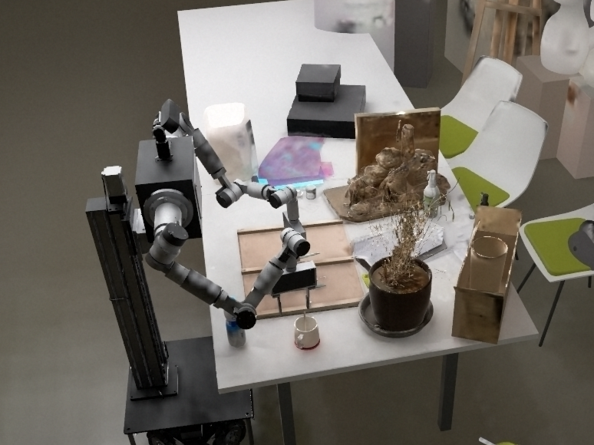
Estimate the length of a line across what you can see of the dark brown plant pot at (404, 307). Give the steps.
Physical span: about 49.3 cm
Edge pixels: (388, 329), (420, 198)
Span in the image = sqrt((420 - 388)^2 + (329 - 198)^2) = 135 px
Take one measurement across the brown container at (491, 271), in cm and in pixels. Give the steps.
Physical span: about 11.7 cm
Edge pixels: (470, 261), (504, 266)
Span in the image = sqrt((504 - 470)^2 + (266 - 261)^2) = 34 px
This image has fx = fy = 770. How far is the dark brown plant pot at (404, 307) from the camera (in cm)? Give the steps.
Depth = focal length * physical span / span in the image = 770 * 49.3 / 135 = 281.2 cm
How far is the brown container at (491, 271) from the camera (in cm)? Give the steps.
Depth = focal length * physical span / span in the image = 770 * 11.7 / 34 = 265.0 cm
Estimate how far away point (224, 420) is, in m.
3.03
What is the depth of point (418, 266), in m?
2.80
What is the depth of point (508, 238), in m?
2.89
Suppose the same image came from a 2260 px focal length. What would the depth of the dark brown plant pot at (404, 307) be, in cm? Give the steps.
Depth = focal length * physical span / span in the image = 2260 * 49.3 / 135 = 825.3 cm
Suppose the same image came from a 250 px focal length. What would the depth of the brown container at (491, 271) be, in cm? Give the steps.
Depth = focal length * physical span / span in the image = 250 * 11.7 / 34 = 86.0 cm
